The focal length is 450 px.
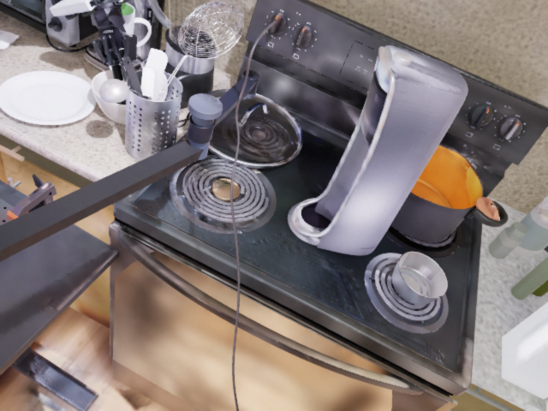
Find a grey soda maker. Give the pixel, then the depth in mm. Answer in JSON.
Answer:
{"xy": [339, 223], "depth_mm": 897}

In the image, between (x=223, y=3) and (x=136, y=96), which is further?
(x=223, y=3)

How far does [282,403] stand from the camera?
1092 millimetres

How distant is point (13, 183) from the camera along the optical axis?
3.785 ft

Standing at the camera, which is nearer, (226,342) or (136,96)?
(136,96)

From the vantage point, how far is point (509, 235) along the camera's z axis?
109.9 cm

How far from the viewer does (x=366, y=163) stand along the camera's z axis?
782mm

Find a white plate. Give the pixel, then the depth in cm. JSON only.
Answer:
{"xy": [43, 92], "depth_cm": 112.4}

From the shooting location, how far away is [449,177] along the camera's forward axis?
1117 millimetres

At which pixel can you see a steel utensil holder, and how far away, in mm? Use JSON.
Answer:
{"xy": [175, 104], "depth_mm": 965}

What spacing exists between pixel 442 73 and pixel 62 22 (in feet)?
3.310

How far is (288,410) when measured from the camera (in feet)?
3.624

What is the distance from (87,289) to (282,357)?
2.544 feet

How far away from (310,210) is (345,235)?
12.5 cm

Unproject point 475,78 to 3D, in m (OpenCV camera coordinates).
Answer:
(0.470, -0.296, 1.039)

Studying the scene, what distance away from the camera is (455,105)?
706 millimetres

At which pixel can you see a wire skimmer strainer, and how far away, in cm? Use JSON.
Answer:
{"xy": [179, 36], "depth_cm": 101.6}

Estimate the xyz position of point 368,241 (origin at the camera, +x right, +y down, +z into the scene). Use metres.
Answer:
(0.198, 0.074, 0.934)

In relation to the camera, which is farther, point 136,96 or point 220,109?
point 136,96

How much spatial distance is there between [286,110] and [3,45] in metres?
0.778

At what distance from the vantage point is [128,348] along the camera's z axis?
1.252m
